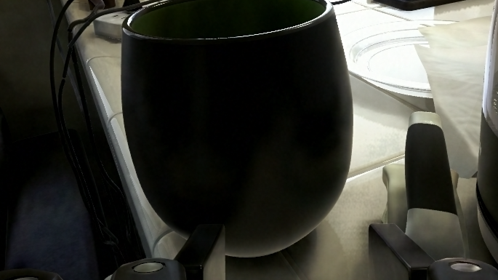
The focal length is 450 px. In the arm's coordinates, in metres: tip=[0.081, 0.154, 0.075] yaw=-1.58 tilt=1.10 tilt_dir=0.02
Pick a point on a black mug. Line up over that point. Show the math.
Black mug: pixel (214, 82)
Spot straight below the gripper: below the picture
Gap right in the picture ≈ -0.025 m
Gap up in the picture ≈ 0.053 m
Picture right, in the arm's axes = (cos(yaw), sin(yaw)) = (cos(-1.58), sin(-1.58)) = (-0.009, -1.000)
Picture up, in the arm's axes = (-sin(yaw), cos(yaw)) = (1.000, -0.009)
Move = gap right × picture right + gap up × picture up = -0.025 × (-0.009, -1.000) + 0.053 × (1.000, -0.009) = (0.053, 0.025) m
Goal = tip + move = (0.081, 0.154) + (0.053, 0.025) = (0.134, 0.179) m
Length of the move = √(0.053² + 0.025²) = 0.059 m
Lined up before the move (within 0.02 m)? 0.059 ≥ 0.02, so no
